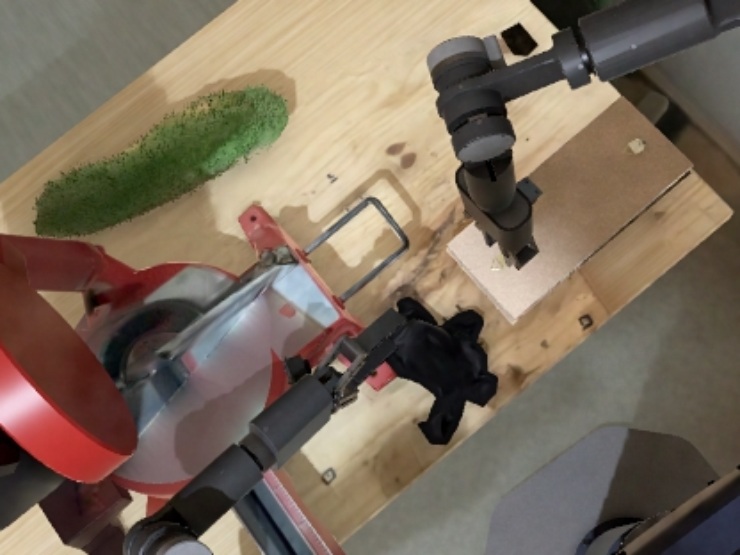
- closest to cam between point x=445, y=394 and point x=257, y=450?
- Point x=257, y=450.
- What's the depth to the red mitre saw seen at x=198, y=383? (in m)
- 1.25 meters.
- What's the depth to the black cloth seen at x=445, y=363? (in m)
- 1.26 meters.
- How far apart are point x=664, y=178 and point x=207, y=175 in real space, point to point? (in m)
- 0.59 meters.
